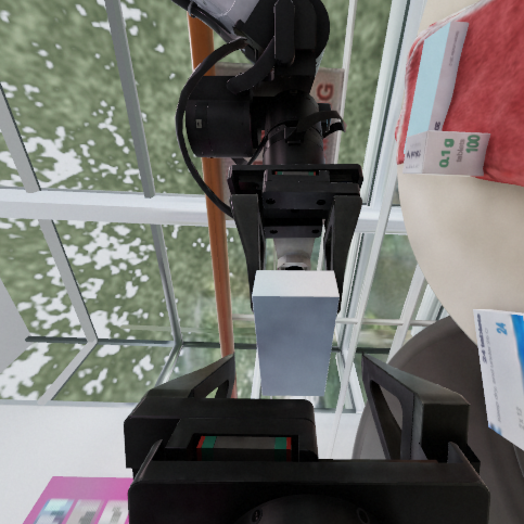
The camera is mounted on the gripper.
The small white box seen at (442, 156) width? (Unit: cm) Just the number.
4.3
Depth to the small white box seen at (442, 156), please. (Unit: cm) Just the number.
25.5
